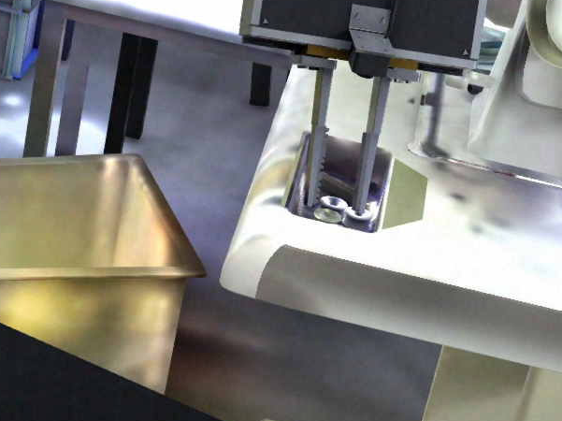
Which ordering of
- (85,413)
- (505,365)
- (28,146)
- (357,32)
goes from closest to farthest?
(357,32)
(85,413)
(505,365)
(28,146)

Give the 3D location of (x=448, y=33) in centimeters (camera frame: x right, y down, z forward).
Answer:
(11.4, -12.1, 128.0)

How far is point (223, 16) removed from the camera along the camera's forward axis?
232.9cm

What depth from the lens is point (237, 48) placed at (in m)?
2.337

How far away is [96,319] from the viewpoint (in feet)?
6.927

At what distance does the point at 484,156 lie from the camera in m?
1.421

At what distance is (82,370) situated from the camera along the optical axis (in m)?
1.883

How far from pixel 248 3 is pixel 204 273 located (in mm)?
873

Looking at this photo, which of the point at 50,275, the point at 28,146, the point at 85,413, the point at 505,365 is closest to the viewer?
the point at 85,413

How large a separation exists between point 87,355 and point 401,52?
37.26 inches

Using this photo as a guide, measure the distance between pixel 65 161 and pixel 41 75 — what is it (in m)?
0.158

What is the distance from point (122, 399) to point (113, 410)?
2.4 cm

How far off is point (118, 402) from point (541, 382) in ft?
2.001

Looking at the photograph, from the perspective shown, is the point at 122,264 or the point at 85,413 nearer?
the point at 85,413

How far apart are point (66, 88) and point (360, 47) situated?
144.4cm

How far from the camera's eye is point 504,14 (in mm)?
1374

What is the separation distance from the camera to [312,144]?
1287 mm

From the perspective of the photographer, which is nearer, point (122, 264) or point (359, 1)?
point (359, 1)

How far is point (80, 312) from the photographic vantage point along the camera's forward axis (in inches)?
82.63

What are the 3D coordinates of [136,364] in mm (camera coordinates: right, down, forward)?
(-167, 177, 2161)

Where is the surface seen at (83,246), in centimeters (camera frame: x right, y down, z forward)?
(-24.6, 4.5, 234.3)

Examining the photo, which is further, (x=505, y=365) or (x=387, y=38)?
(x=505, y=365)

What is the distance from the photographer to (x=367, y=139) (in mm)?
1291
